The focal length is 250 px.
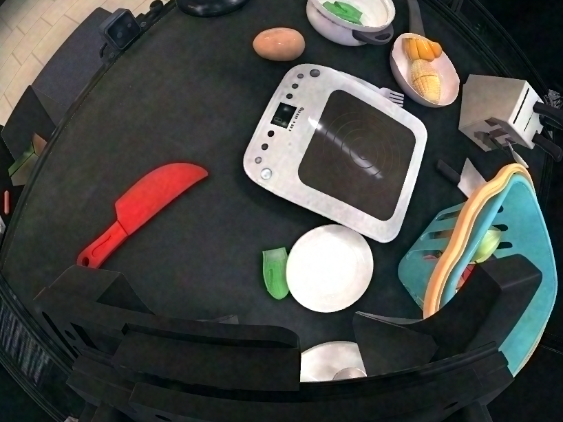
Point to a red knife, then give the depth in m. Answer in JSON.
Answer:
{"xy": [164, 183], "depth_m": 0.248}

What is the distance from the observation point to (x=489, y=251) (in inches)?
8.90

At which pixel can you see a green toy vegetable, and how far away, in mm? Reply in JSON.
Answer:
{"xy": [271, 264], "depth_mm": 261}

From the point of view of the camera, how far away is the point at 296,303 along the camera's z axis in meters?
0.269

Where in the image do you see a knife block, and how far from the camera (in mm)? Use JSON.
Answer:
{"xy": [508, 121], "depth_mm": 198}

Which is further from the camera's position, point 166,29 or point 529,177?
point 166,29

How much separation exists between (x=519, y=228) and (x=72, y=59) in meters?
1.840

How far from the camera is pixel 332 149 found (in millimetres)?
240

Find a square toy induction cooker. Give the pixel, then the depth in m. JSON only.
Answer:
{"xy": [361, 174], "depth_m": 0.244}

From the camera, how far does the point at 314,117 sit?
238 millimetres

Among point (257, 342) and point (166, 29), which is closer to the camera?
point (257, 342)

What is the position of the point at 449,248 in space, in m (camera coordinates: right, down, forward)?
(0.127, 0.031, 0.161)

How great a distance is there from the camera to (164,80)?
0.251 meters

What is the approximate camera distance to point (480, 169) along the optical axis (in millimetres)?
306

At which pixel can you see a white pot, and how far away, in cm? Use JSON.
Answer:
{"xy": [378, 17], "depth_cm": 26.3}

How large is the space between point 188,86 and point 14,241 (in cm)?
34.9

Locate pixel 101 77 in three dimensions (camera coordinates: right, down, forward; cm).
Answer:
(-24.0, -17.3, 24.0)

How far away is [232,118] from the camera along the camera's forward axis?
0.261 m

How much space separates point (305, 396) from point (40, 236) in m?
0.382

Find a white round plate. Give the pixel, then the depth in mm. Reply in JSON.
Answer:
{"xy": [312, 272], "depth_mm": 268}

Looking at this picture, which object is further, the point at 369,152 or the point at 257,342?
the point at 369,152

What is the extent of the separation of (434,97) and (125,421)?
1.208 ft

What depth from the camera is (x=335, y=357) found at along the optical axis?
0.262 meters
